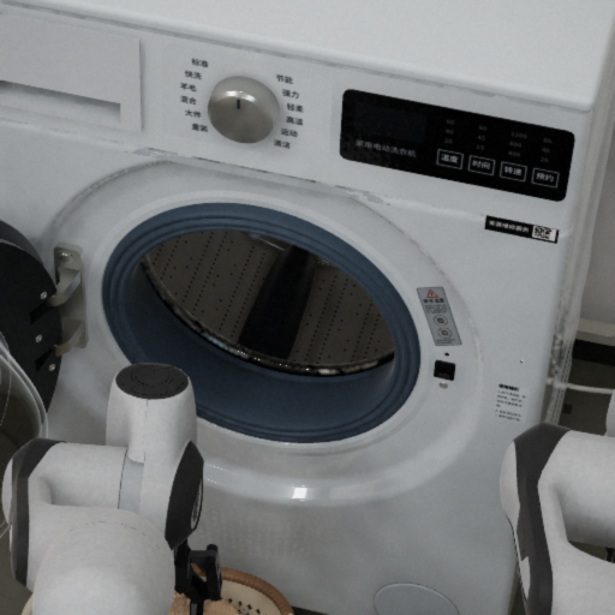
The washer knob near (237,101) appears at a camera distance of 1.81 m.
The camera's distance to point (557,537) comes out to 1.64 m.
In the comparison between point (376,34) and point (317,543), the closer to the camera is point (376,34).
Comparing point (284,314) with point (607,499), the object at greater depth is point (284,314).
